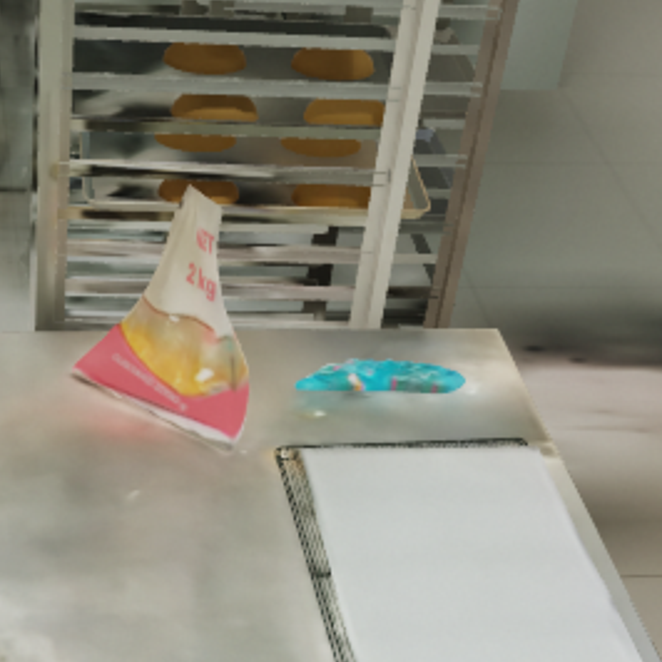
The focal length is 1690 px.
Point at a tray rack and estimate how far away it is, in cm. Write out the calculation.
Pixel: (51, 242)
Edge pixels: (35, 30), (432, 39)
Apparent size = √((432 − 35)² + (39 − 30)²) = 397 px
Actual size ≈ 61.8 cm
Depth = focal length × actual size ÷ apparent size = 1690 × 61.8 ÷ 397 = 263.1 cm
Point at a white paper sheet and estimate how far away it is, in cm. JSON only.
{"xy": [419, 568], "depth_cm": 245.4}
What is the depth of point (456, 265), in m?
3.657
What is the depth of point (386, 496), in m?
2.572
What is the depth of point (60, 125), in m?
2.710
